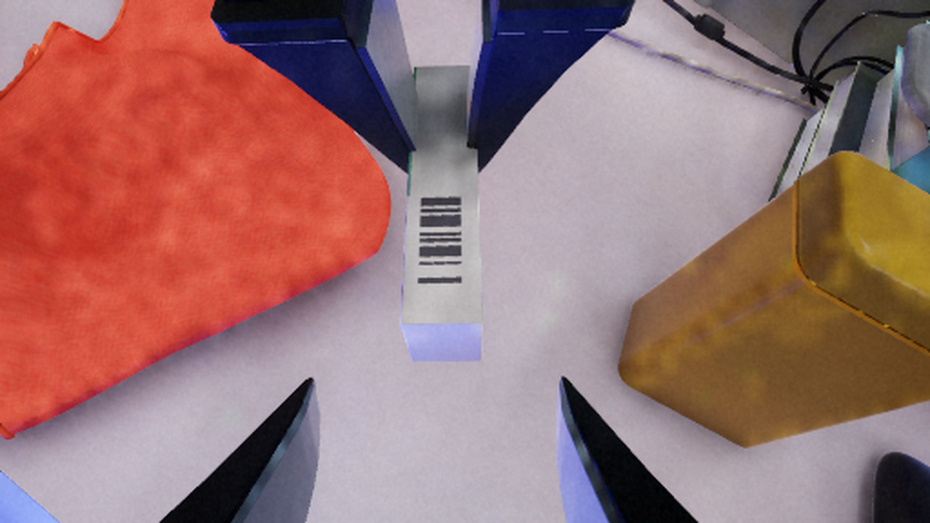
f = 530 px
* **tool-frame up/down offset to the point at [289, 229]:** down 1.8 centimetres
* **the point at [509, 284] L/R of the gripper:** right
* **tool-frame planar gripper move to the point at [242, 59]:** left 9.6 centimetres, up 4.1 centimetres
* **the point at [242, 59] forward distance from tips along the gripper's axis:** 17.4 centimetres
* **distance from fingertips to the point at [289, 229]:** 13.5 centimetres
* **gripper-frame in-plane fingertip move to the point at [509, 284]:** right 2.9 centimetres, down 6.6 centimetres
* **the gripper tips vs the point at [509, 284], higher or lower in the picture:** lower
